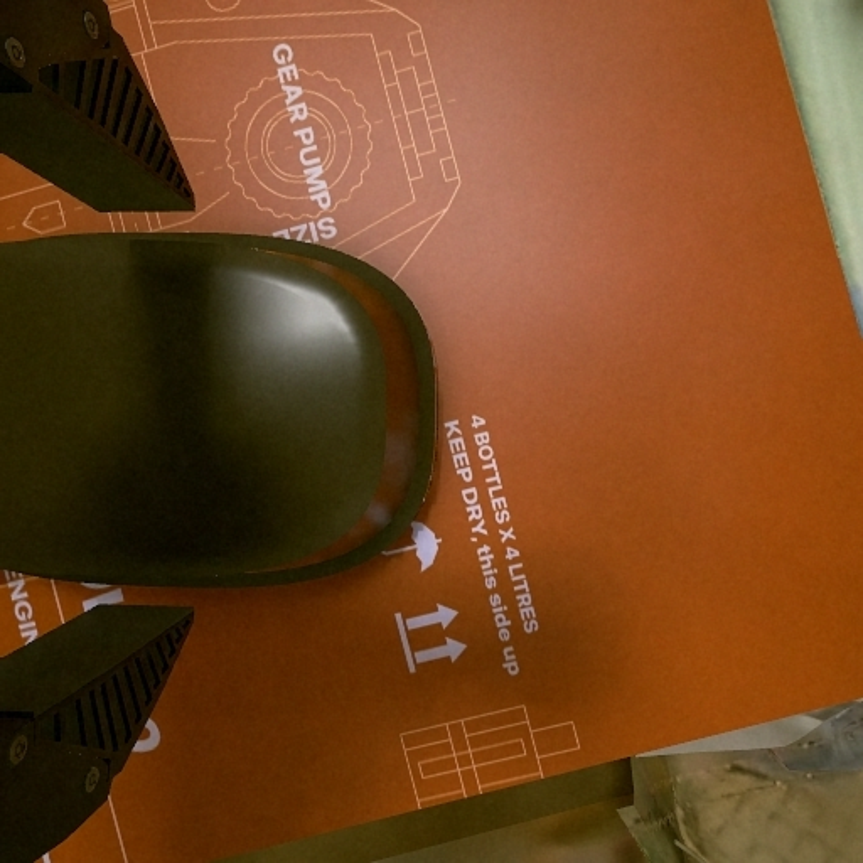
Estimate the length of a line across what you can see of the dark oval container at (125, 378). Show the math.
Actual size ≈ 12.5 cm
Edges: (219, 232), (219, 588)
Size in pixels = 588 − 232 = 356 px
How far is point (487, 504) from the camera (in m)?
0.24
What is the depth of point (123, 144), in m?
0.14
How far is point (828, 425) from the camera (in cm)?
23.7
